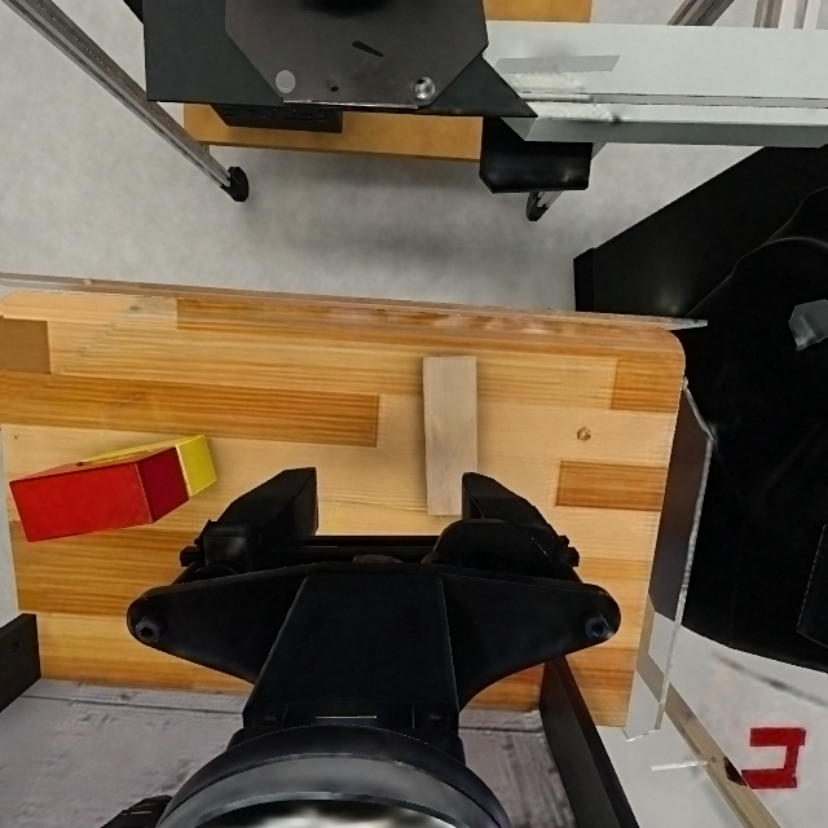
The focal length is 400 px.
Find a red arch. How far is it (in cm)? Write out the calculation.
Location: (102, 492)
Edges: (94, 464), (105, 530)
Span in the image = sqrt((105 - 94)**2 + (530 - 464)**2) = 67 px
Actual span ~ 3.1 cm
Depth = focal length * actual span / span in the image = 400 * 3.1 / 67 = 18.5 cm
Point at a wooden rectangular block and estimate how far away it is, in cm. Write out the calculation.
Location: (446, 400)
Edges: (448, 355), (453, 514)
Span in the image = sqrt((453 - 448)**2 + (514 - 355)**2) = 159 px
Actual span ~ 8.9 cm
Depth = focal length * actual span / span in the image = 400 * 8.9 / 159 = 22.4 cm
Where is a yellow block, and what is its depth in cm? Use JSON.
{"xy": [199, 463], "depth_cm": 22.4}
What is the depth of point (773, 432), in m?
0.31
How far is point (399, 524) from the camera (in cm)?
24.3
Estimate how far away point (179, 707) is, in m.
0.25
